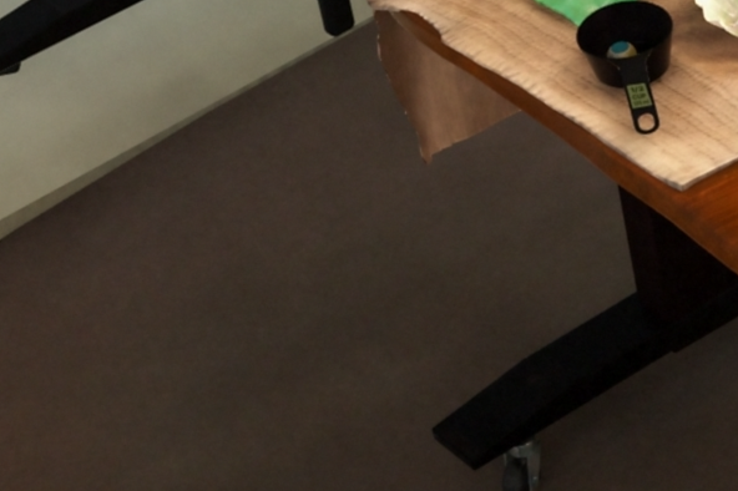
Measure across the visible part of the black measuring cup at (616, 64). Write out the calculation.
Actual size ≈ 6.6 cm
Opposite edges: (587, 62), (666, 69)
Size in pixels = √((666 - 587)² + (69 - 62)²) = 79 px
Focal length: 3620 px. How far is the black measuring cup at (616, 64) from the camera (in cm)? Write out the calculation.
Distance from the camera = focal length × actual size / size in pixels = 3620 × 6.6 / 79 = 302.4 cm
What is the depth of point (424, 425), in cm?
395.4
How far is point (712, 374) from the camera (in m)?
3.943
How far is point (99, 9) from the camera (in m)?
4.665
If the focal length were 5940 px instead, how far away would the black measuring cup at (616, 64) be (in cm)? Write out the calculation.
Distance from the camera = focal length × actual size / size in pixels = 5940 × 6.6 / 79 = 496.3 cm
